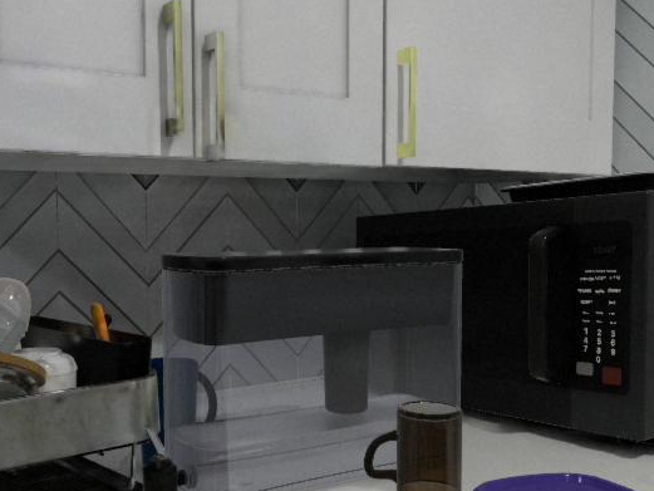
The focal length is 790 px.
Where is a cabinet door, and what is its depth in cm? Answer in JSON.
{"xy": [291, 35], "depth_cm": 102.4}
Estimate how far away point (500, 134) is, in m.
1.235
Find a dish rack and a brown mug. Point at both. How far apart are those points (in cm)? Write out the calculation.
Dish rack: pixel (91, 412), depth ≈ 77.5 cm
Brown mug: pixel (422, 474), depth ≈ 82.9 cm
Difference in the image plane ≈ 34.2 cm
Depth difference = 82.9 - 77.5 = 5.4 cm
Distance = sqrt(difference in the image plane^2 + depth difference^2) = sqrt(34.2^2 + 5.4^2) = 34.6 cm
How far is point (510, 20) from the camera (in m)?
1.244
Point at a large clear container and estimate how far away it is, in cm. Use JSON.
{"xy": [333, 372], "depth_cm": 86.4}
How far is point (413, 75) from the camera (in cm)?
109.2
